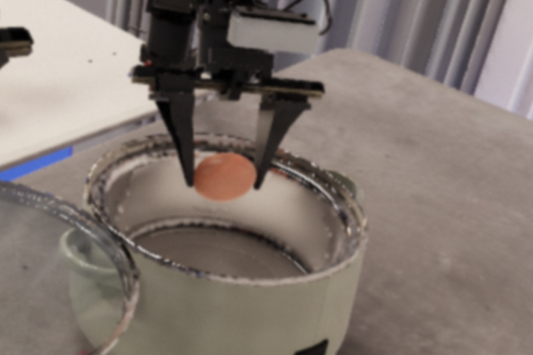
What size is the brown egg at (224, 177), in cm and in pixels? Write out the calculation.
Actual span ~ 5.4 cm
Edges: (193, 177), (256, 177)
Apparent span = 256 - 193 = 63 px
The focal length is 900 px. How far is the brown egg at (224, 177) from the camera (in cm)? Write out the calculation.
Depth = focal length * actual span / apparent span = 900 * 5.4 / 63 = 77.1 cm
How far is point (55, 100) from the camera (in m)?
1.134
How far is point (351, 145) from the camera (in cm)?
121.0
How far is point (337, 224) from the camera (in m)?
0.785
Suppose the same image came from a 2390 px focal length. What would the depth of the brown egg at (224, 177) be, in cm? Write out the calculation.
Depth = focal length * actual span / apparent span = 2390 * 5.4 / 63 = 204.9 cm
